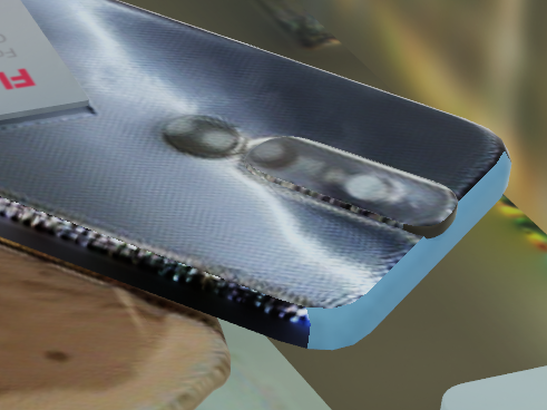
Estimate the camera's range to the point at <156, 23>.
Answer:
Approximately 59.8 centimetres.
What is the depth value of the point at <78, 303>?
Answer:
Approximately 52.5 centimetres.
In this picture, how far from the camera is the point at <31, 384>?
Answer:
Approximately 50.3 centimetres.
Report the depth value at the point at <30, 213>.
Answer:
Approximately 53.6 centimetres.
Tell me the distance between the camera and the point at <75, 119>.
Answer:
Approximately 56.2 centimetres.
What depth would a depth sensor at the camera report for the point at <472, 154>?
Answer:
Approximately 56.7 centimetres.
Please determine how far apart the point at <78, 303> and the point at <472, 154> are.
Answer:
Approximately 8.7 centimetres.
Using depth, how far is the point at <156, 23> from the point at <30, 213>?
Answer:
Approximately 7.5 centimetres.
